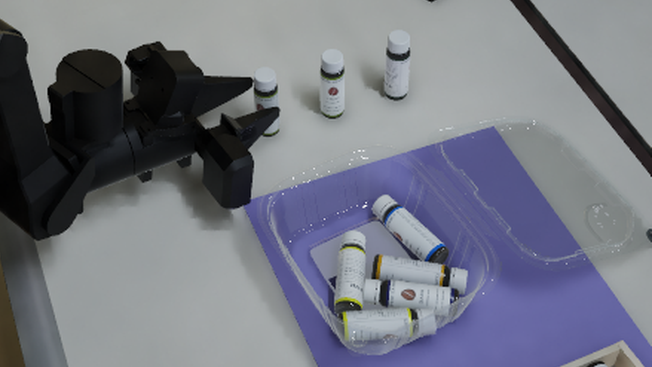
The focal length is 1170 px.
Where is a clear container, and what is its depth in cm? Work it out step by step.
Position in the image: (535, 177)
Endpoints: (295, 280), (589, 160)
Apparent span = sqrt((589 - 295)^2 + (280 - 160)^2) = 318 px
Physical span: about 30.1 cm
Depth = focal length * physical span / apparent span = 1170 * 30.1 / 318 = 110.7 cm
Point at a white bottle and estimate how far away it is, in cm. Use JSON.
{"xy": [415, 232], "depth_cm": 102.2}
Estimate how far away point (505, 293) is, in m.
0.999
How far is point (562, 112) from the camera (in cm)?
114.4
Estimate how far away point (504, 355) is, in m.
0.956
